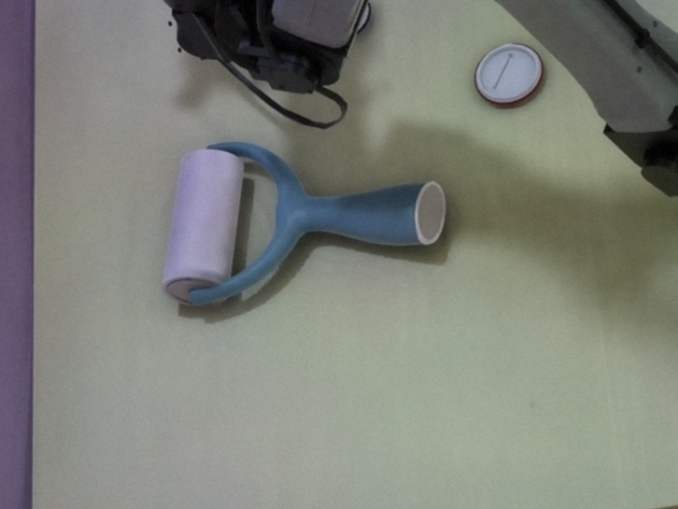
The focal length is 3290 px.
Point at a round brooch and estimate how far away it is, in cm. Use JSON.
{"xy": [499, 78], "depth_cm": 233.5}
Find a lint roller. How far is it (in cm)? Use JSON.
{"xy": [360, 219], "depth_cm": 228.6}
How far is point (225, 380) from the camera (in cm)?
229.7
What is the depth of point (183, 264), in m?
2.301
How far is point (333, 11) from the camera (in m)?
2.123
